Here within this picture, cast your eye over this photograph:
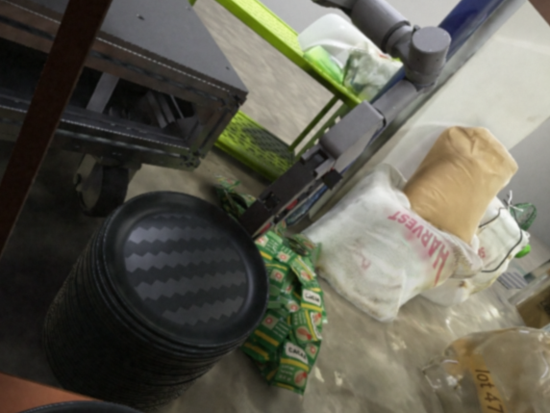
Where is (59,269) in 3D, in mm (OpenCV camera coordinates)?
(-368, 106, 648)

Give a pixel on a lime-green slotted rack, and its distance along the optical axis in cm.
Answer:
[288,48], 100.4 cm

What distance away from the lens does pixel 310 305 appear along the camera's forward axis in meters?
0.82

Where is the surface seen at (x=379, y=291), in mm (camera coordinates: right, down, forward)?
(312, 252, 1102)

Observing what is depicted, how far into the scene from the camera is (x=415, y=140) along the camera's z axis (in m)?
1.16

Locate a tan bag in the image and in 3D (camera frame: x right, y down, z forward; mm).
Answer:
[446, 193], at (471, -37, 1003)

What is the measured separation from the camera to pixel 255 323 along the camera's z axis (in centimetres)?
53.7

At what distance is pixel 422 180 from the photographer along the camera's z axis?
1.05m

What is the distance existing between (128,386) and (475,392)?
965 mm

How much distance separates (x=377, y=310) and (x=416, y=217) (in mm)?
328

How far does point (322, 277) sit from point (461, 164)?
0.51 m

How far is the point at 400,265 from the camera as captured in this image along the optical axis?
1051 millimetres

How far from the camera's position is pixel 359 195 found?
109.7 centimetres

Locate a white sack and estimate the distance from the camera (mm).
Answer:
(354, 258), 1059 mm

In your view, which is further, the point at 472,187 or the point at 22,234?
the point at 472,187

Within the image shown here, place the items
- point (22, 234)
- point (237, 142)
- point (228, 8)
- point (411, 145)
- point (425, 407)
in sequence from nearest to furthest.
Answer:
point (22, 234)
point (228, 8)
point (425, 407)
point (411, 145)
point (237, 142)

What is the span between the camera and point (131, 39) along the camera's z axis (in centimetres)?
45.9

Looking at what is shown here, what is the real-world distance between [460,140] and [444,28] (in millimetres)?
309

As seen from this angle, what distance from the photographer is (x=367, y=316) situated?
1146mm

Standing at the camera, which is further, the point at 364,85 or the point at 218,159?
the point at 218,159
